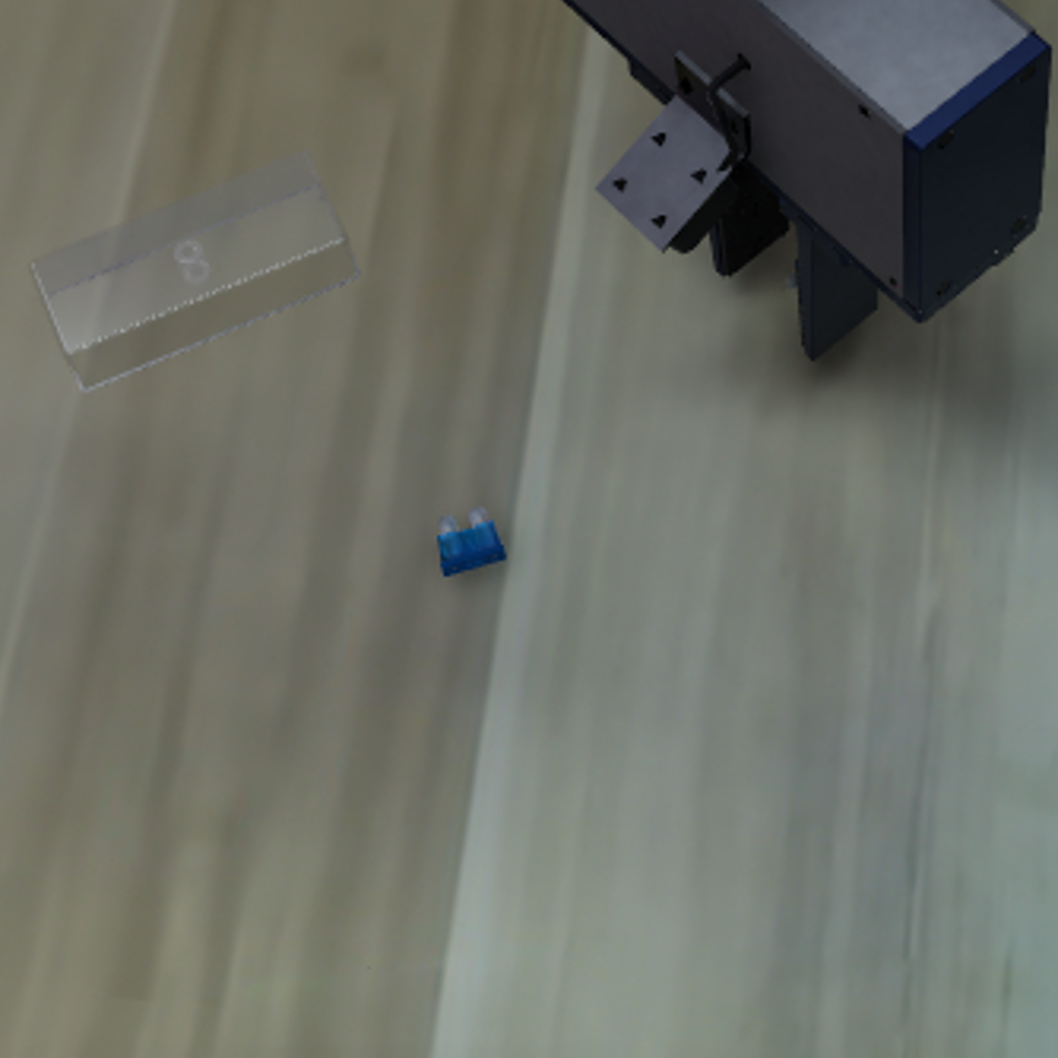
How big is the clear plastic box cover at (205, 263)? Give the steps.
Actual size: about 9.2 cm
Edges: (50, 329), (335, 210)
Apparent size = sqrt((335 - 50)^2 + (329 - 210)^2) = 309 px
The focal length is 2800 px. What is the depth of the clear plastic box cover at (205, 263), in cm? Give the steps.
Distance from the camera = focal length * actual size / apparent size = 2800 * 9.2 / 309 = 83.4 cm
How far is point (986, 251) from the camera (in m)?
0.719
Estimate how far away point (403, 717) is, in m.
0.794
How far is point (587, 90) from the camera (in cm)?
90.0
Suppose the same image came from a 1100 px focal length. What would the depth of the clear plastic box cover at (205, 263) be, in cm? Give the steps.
Distance from the camera = focal length * actual size / apparent size = 1100 * 9.2 / 309 = 32.8 cm
